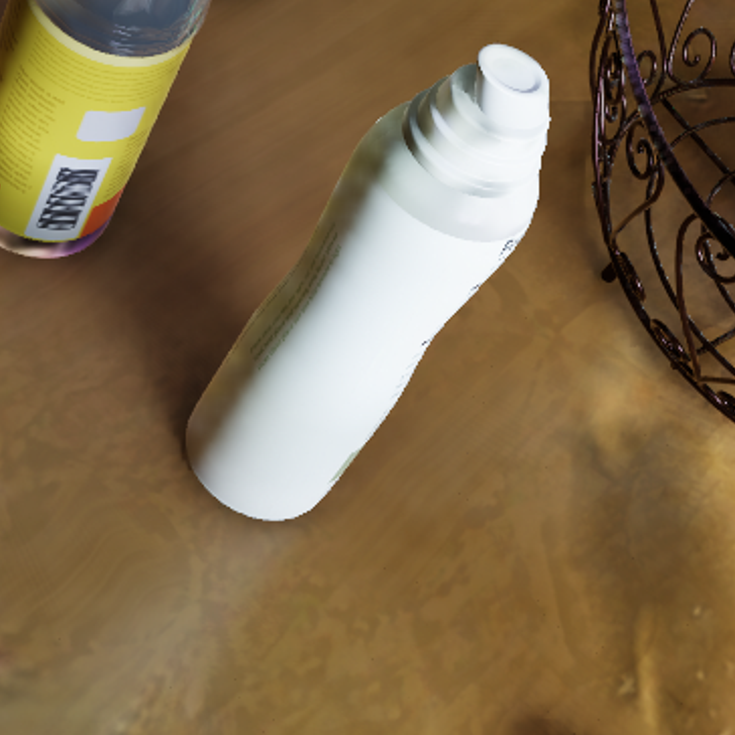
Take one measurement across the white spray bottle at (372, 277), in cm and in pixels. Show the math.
Physical size ≈ 4.7 cm
Endpoints: (313, 231), (439, 328)
Size in the image = √((439 − 313)² + (328 − 231)²) = 159 px
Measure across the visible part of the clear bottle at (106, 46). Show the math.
Physical size ≈ 5.9 cm
Endpoints: (4, 12), (177, 71)
Size in the image = √((177 − 4)² + (71 − 12)²) = 183 px
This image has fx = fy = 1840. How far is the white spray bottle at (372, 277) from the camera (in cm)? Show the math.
Depth = focal length × physical size ÷ size in the image = 1840 × 4.7 ÷ 159 = 54.4 cm
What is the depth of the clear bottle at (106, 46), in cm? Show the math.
Depth = focal length × physical size ÷ size in the image = 1840 × 5.9 ÷ 183 = 59.3 cm
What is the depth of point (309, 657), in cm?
59.9
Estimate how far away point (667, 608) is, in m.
0.654
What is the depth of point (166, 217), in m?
0.689
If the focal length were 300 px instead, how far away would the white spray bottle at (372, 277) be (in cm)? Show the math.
Depth = focal length × physical size ÷ size in the image = 300 × 4.7 ÷ 159 = 8.9 cm
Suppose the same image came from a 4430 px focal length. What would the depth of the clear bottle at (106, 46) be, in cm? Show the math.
Depth = focal length × physical size ÷ size in the image = 4430 × 5.9 ÷ 183 = 142.8 cm
